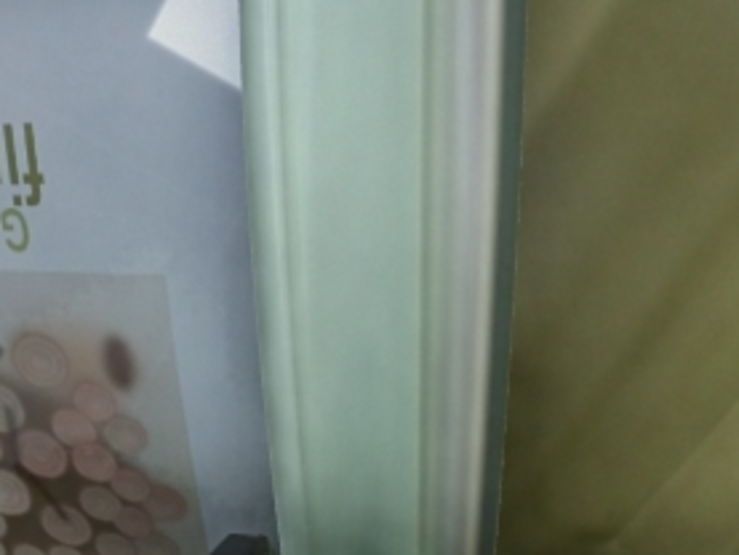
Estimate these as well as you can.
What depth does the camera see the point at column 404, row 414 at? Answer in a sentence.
From the lens, the point at column 404, row 414 is about 0.084 metres away.
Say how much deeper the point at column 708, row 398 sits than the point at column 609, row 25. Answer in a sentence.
The additional distance from the camera to the point at column 708, row 398, beyond the point at column 609, row 25, is 0.026 metres.
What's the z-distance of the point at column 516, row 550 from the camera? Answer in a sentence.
The image puts the point at column 516, row 550 at a depth of 0.145 metres.
